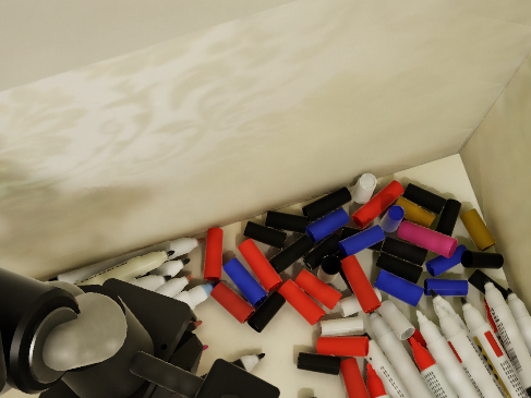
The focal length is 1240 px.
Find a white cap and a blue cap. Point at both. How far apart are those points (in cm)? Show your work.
White cap: pixel (346, 328), depth ~ 107.5 cm
Blue cap: pixel (442, 289), depth ~ 108.1 cm
Difference in the image plane ~ 9.1 cm
Depth difference = 108.1 - 107.5 = 0.6 cm
Distance = sqrt(difference in the image plane**2 + depth difference**2) = sqrt(9.1**2 + 0.6**2) = 9.1 cm
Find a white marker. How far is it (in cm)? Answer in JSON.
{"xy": [499, 372], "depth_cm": 105.4}
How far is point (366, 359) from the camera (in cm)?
107.7
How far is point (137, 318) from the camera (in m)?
0.758
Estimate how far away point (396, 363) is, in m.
1.066
